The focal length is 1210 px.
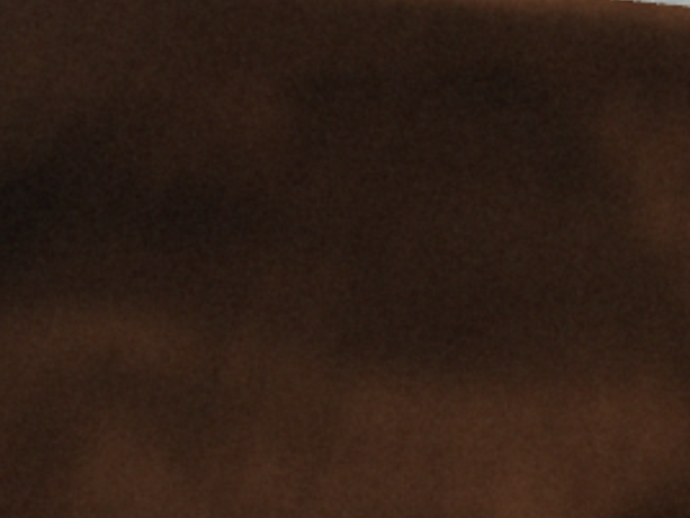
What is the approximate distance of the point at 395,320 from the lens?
8.94 inches

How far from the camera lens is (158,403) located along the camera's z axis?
22.5 cm

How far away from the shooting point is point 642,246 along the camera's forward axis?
228 mm

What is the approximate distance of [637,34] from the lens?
255 millimetres

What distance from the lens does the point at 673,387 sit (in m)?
0.212

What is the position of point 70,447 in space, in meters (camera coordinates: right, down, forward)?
(-0.046, 0.032, 0.223)

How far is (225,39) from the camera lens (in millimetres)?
268

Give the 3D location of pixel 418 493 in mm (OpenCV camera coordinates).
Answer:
(13, 40, 209)

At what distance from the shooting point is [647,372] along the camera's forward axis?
0.214m

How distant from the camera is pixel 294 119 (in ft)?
0.835

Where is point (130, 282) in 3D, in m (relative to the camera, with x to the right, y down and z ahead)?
(-0.039, 0.004, 0.239)

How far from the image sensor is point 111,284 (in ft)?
0.785
